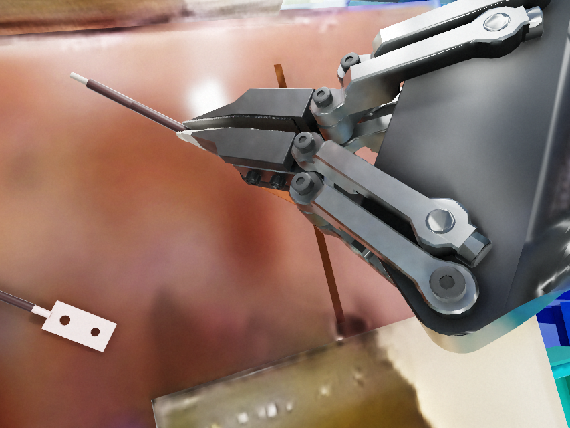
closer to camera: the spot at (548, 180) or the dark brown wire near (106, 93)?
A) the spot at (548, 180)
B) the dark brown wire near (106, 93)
A)
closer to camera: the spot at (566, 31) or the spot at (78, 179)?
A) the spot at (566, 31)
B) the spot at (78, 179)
A)
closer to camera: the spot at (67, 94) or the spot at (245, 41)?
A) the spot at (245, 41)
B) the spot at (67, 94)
B)
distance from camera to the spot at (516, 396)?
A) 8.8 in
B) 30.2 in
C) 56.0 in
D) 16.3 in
A)
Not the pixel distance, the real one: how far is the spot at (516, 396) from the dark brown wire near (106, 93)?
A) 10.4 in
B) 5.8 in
A)
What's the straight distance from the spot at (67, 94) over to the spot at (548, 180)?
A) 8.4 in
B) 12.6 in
A)
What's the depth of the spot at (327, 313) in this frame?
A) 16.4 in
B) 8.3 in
B)
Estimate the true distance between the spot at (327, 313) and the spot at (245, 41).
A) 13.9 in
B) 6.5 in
B)
